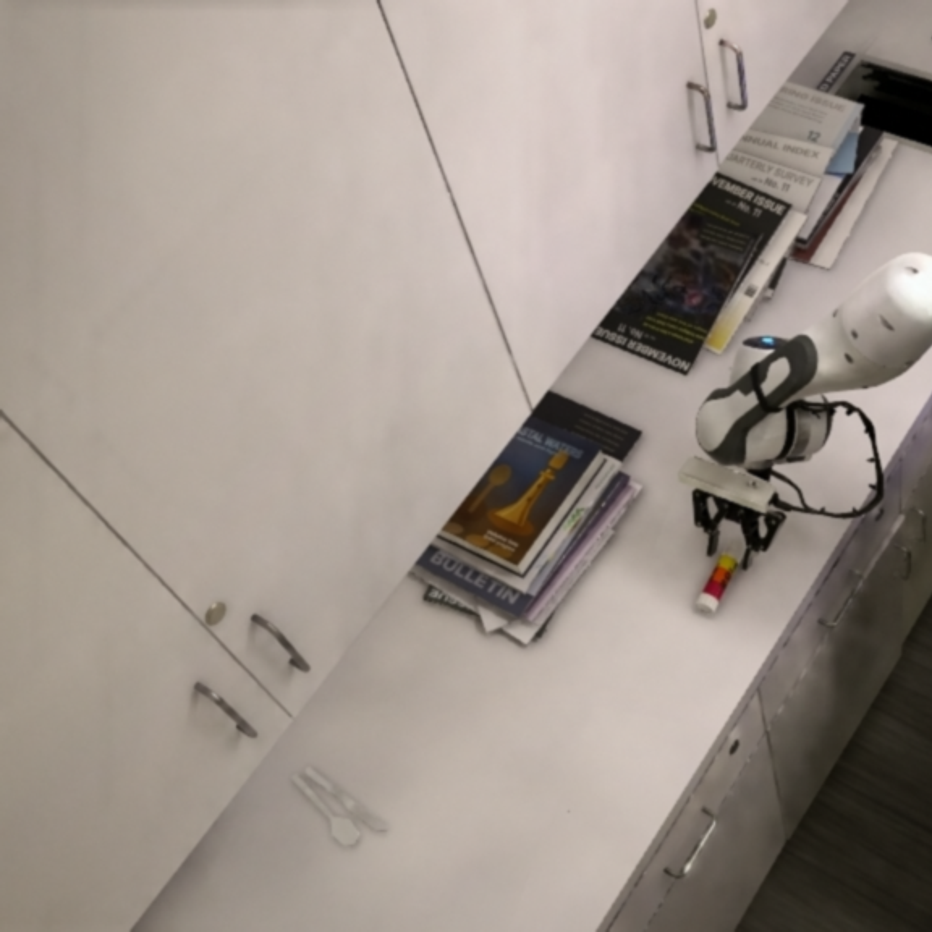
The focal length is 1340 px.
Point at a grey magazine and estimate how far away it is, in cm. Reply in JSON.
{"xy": [788, 154], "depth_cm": 231.3}
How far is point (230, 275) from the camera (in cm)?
110.3
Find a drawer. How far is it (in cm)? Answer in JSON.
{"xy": [733, 743], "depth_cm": 194.3}
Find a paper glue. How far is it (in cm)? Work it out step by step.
Pixel: (720, 571)
Opposite edges: (702, 611), (731, 557)
Size in pixels = √((731 - 702)² + (611 - 557)²) = 61 px
Real size ≈ 9.0 cm
Depth = focal length × real size / size in pixels = 1340 × 9.0 / 61 = 197.7 cm
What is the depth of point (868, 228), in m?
2.318
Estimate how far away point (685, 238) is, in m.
2.289
